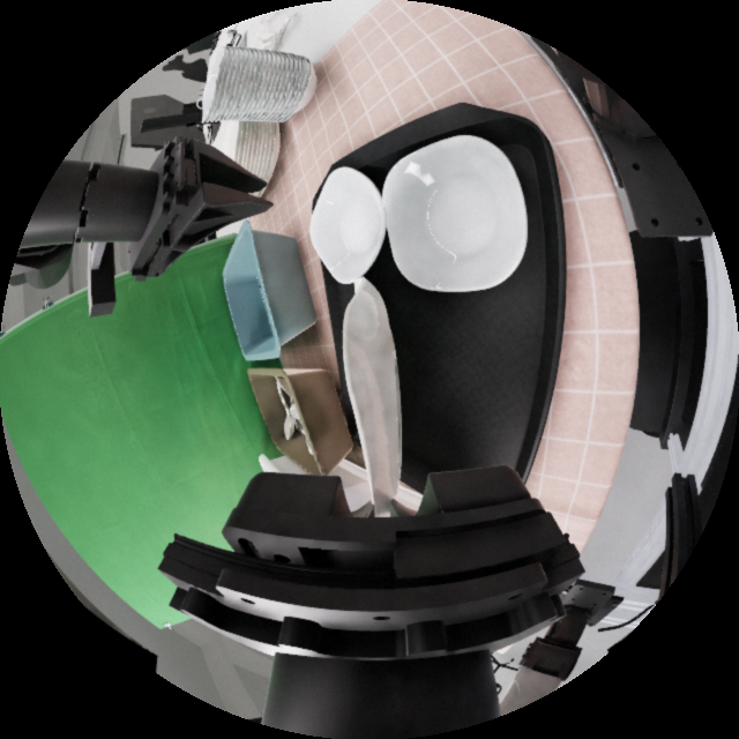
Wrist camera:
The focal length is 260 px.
Operator: Which has the larger distance to the camera, the white dish seen at 359,239 or the blue bin seen at 260,320?
Robot: the blue bin
Operator: Which has the larger distance to the camera, point 322,133 or the brown bin seen at 320,400?
Robot: the brown bin seen at 320,400
Operator: Which has the larger distance to the camera, the white square plate seen at 368,355 or point 460,505?
Robot: the white square plate seen at 368,355
Operator: Which has the larger distance to the camera, point 290,226 or point 335,219?
Robot: point 290,226
Operator: Which has the larger distance to the camera, point 431,261 or point 131,520?
Robot: point 131,520
Operator: What's the straight distance from the blue bin seen at 260,320 over to the white dish seen at 359,239 in mm?
Robot: around 409 mm
Operator: Can you tell how far point 199,368 is from the camera in mm?
Robot: around 525 mm
Operator: Estimate the distance that separates the white square plate seen at 368,355 and the brown bin seen at 320,400. [mm]
Robot: around 327 mm
